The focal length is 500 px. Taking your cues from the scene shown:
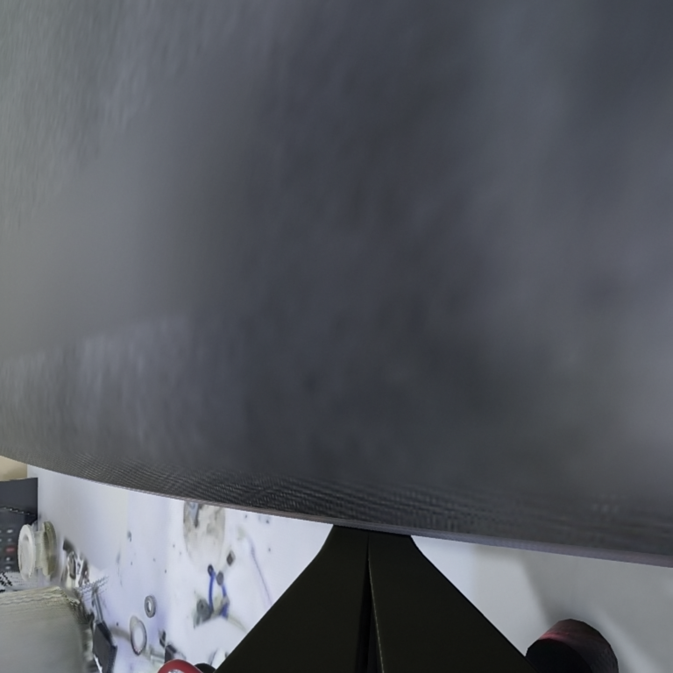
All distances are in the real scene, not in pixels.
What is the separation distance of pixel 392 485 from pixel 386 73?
52 millimetres

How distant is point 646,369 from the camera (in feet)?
0.138

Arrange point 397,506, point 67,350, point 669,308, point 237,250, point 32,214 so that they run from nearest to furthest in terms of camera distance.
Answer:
point 669,308
point 397,506
point 237,250
point 67,350
point 32,214

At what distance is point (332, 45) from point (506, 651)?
79mm

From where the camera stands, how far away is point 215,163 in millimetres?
93

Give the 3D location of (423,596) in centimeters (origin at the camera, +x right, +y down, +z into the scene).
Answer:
(1.1, 3.3, 6.3)

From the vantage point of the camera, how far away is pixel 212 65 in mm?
96

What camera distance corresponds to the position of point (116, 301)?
0.121m

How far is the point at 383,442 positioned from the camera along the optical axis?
0.205 feet

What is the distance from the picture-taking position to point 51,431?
0.152m

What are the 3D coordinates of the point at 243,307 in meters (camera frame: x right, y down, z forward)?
(-0.015, -0.005, 0.083)

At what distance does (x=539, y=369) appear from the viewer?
0.048m

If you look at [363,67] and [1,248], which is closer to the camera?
[363,67]

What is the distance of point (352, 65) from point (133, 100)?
7.6cm

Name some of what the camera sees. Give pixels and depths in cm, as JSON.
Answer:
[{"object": "plastic reel", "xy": [34, 552], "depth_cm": 40.6}]

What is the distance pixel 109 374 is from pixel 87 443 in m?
0.025

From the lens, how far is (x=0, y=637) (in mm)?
323

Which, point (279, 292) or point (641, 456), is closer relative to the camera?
point (641, 456)
